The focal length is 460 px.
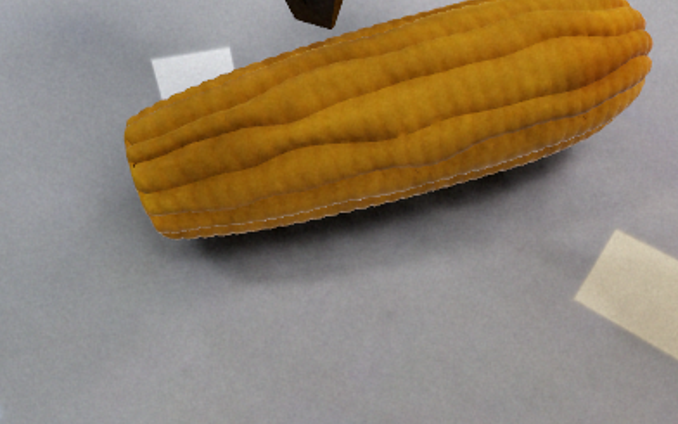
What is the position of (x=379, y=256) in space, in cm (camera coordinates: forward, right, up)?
(14.5, 1.3, -1.5)

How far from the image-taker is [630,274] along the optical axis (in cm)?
14.0

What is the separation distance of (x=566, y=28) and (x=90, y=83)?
18.9 centimetres

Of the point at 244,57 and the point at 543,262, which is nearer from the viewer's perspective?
the point at 543,262

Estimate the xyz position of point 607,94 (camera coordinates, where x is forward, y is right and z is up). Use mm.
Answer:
(134, 76, 33)

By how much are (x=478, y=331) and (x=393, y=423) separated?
35 mm

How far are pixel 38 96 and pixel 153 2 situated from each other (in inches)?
3.24

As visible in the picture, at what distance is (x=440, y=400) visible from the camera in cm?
11.8

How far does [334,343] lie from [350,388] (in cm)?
1.3

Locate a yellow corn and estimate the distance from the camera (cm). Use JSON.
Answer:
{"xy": [580, 61], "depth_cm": 12.7}

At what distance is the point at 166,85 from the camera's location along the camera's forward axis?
0.658 ft

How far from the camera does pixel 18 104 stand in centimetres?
19.6

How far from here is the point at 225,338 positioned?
5.10 inches

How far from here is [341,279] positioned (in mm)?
140

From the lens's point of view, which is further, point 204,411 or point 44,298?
point 44,298

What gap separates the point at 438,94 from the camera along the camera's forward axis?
12.0 cm

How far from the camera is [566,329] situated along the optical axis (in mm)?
130
